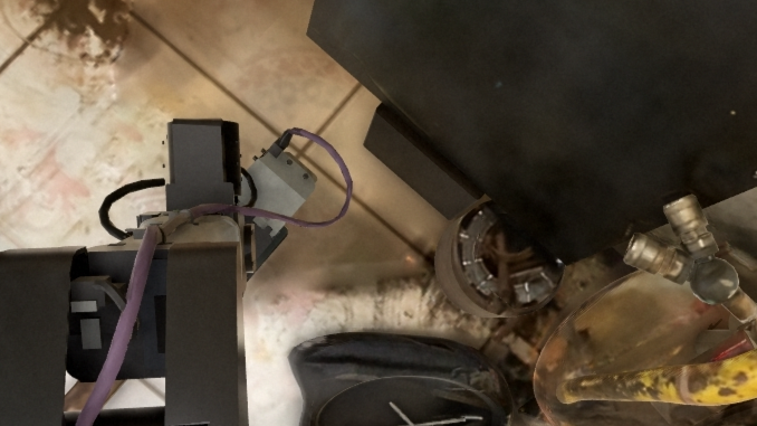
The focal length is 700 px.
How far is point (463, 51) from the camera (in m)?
0.529
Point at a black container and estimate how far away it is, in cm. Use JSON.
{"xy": [367, 424], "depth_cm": 76.7}
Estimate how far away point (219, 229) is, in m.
0.420
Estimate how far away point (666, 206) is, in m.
0.473
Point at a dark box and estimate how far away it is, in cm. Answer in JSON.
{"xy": [385, 130], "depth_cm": 70.0}
